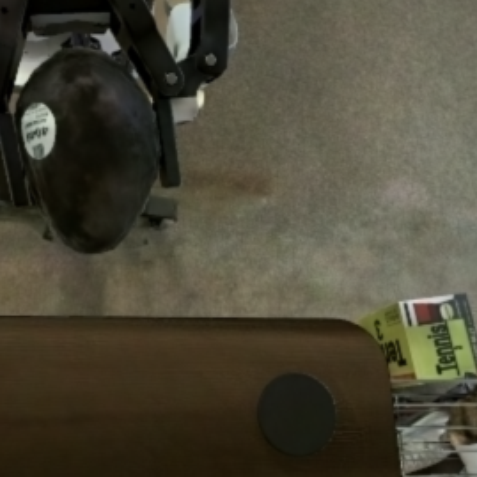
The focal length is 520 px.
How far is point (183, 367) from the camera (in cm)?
17.5
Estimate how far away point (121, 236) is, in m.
0.228
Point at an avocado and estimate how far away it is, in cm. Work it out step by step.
Pixel: (87, 190)
Endpoints: (68, 48), (113, 249)
Size in the image = √((113 - 68)² + (249 - 48)²) = 206 px
Actual size ≈ 8.2 cm
Depth = focal length · actual size / size in the image = 520 · 8.2 / 206 = 20.7 cm
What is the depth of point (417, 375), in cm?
140.6
